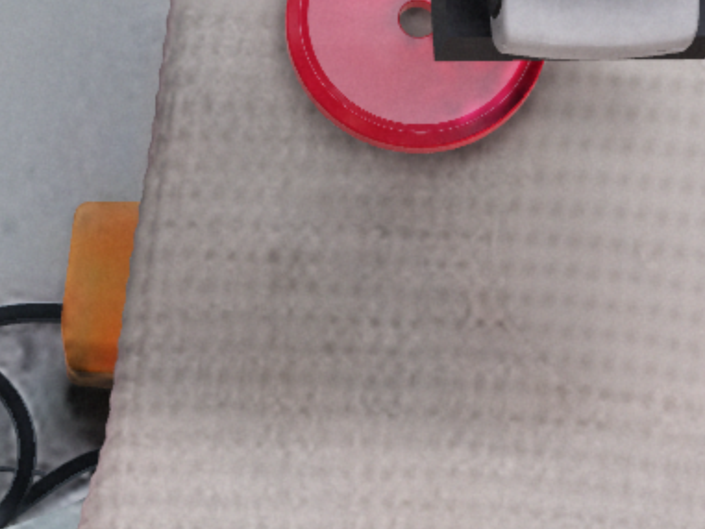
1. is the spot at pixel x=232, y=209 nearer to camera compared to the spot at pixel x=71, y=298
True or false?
true
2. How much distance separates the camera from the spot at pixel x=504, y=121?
~1.58 m
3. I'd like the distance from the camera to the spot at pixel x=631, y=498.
~1.55 m
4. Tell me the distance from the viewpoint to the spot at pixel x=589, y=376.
~1.56 m
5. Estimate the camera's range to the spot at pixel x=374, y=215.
~1.57 m
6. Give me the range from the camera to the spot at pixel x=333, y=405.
~1.55 m
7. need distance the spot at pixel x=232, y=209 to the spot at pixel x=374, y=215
~0.05 m
